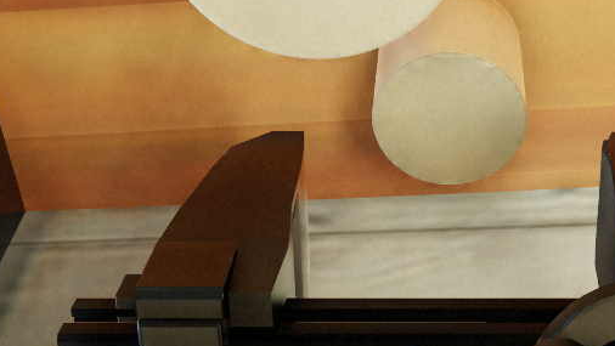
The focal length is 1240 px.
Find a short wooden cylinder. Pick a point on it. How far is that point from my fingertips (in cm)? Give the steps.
Where the fingertips would meet: at (450, 208), depth ~ 20.3 cm
Short wooden cylinder: at (463, 77), depth ~ 22.4 cm
Forward = object depth - fingertip depth = 22.4 - 20.3 = 2.1 cm
Right of the fingertips ~ 0.3 cm
Down from the fingertips ~ -2.3 cm
Straight-line distance = sqrt(forward**2 + right**2 + down**2) = sqrt(2.1**2 + 0.3**2 + (-2.3)**2) = 3.1 cm
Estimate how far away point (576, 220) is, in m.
0.26
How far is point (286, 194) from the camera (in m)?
0.18
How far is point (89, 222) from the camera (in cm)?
27.2
